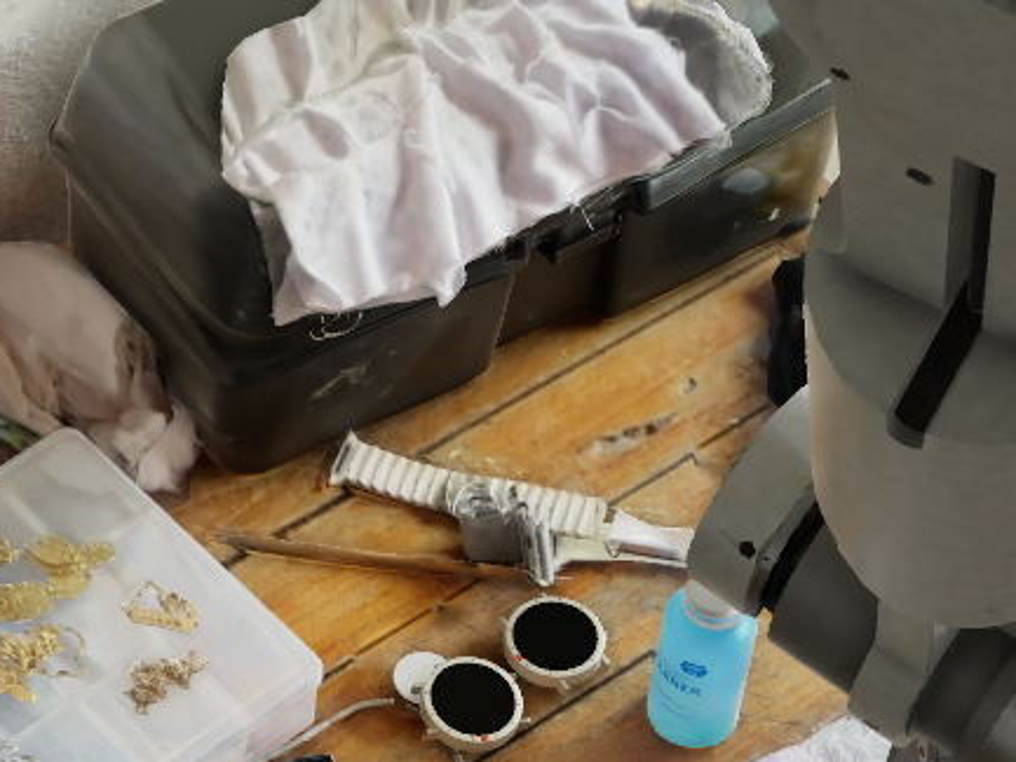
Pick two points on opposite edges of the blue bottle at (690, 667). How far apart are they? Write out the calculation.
True size ≈ 4.1 cm
Endpoints: (654, 660), (745, 680)
Size in pixels = √((745 − 654)² + (680 − 660)²) = 93 px
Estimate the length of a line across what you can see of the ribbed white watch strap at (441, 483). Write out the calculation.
True size ≈ 12.9 cm
Endpoints: (335, 457), (600, 523)
Size in pixels = √((600 − 335)² + (523 − 457)²) = 273 px
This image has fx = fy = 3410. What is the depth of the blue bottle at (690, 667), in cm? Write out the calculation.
Depth = focal length × true size ÷ size in pixels = 3410 × 4.1 ÷ 93 = 150.3 cm
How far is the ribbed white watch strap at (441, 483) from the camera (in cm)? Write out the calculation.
Depth = focal length × true size ÷ size in pixels = 3410 × 12.9 ÷ 273 = 161.1 cm
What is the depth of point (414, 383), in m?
1.62
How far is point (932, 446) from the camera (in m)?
0.68
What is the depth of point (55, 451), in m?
1.56
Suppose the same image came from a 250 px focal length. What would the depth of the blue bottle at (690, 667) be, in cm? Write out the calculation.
Depth = focal length × true size ÷ size in pixels = 250 × 4.1 ÷ 93 = 11.0 cm
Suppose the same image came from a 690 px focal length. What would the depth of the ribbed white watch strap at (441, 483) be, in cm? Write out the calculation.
Depth = focal length × true size ÷ size in pixels = 690 × 12.9 ÷ 273 = 32.6 cm
